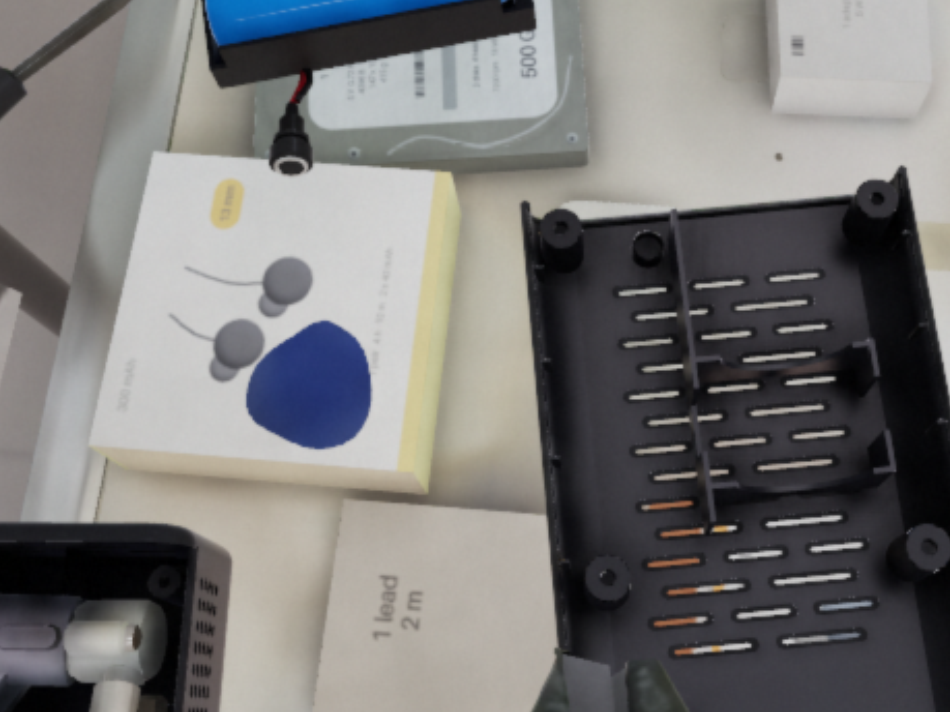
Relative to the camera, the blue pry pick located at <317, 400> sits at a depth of thirty centimetres.
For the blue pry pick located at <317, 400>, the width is three centimetres.
